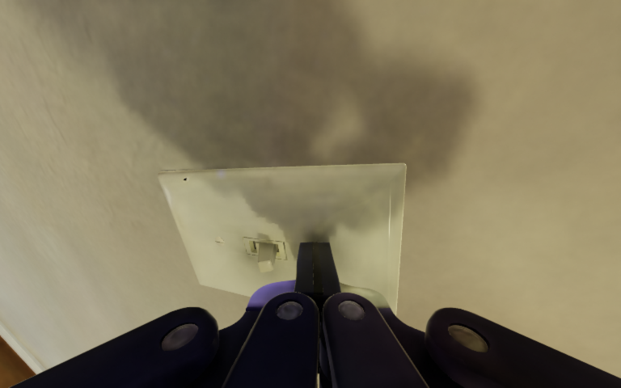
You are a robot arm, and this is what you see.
In the direction the fingers point, how far is pixel 110,82 ahead of the jaws? (in centimetres) Roughly is fine. 2 centimetres
In 3D, how far are the fingertips from pixel 116,202? (in centimetres) Roughly is fine. 15 centimetres
how far do my fingers have to go to hit pixel 187,218, each way
(in centimetres) Roughly is fine. left: 7 centimetres / up: 1 centimetre / forward: 3 centimetres
need to line the fingers up with pixel 110,82, which way, left or right? left
Up or down, going by the wrist camera, to point the end effector at pixel 110,82? up
